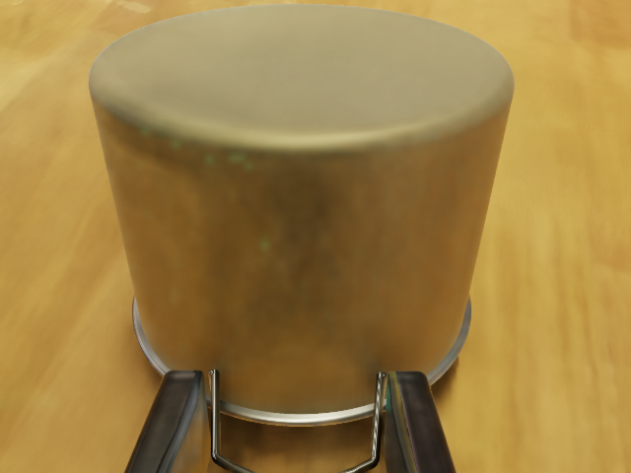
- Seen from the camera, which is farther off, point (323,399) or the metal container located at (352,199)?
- point (323,399)
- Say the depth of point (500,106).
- 10.3 centimetres
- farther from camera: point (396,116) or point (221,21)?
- point (221,21)
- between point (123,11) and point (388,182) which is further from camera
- point (123,11)
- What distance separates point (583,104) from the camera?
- 25.1 centimetres
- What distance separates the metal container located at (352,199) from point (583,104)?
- 20.1 centimetres
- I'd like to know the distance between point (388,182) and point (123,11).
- 23.4 centimetres
